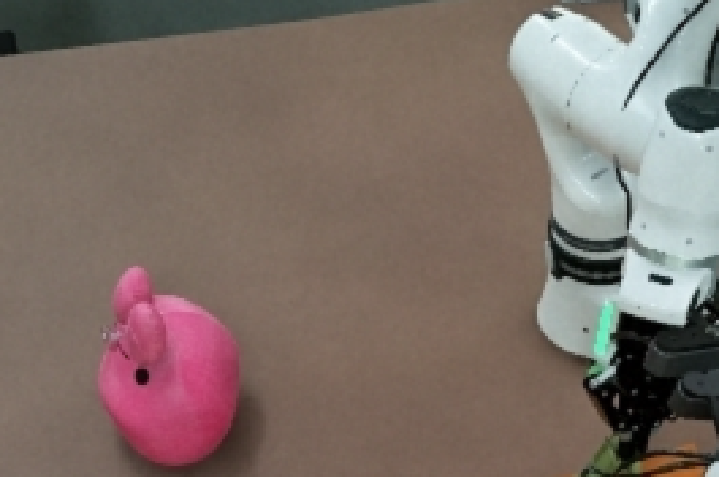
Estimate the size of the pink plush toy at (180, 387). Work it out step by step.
Actual span ≈ 16.4 cm
Endpoints: (103, 336), (230, 420)
Span in the image = √((230 − 103)² + (420 − 336)²) = 152 px
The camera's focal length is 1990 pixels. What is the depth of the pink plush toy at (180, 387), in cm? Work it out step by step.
Distance from the camera = focal length × actual span / span in the image = 1990 × 16.4 / 152 = 214.7 cm
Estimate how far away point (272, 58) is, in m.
2.727
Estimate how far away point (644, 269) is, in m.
1.761
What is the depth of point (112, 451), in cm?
224.8
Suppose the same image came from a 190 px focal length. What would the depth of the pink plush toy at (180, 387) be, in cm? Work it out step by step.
Distance from the camera = focal length × actual span / span in the image = 190 × 16.4 / 152 = 20.5 cm
